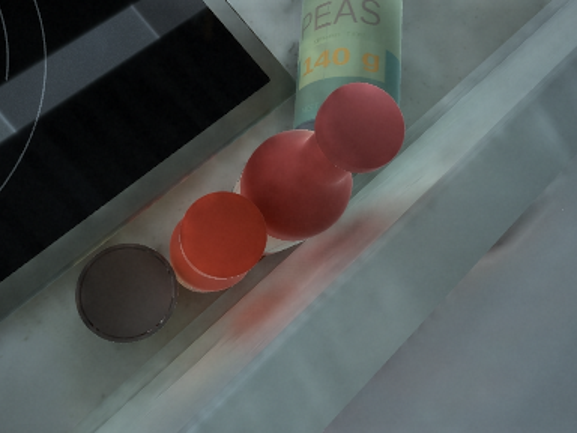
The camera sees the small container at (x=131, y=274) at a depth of 13cm.
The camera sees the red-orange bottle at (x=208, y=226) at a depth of 10cm.
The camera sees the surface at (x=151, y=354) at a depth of 17cm.
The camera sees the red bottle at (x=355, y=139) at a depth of 9cm.
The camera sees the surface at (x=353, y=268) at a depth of 9cm.
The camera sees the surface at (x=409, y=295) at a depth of 9cm.
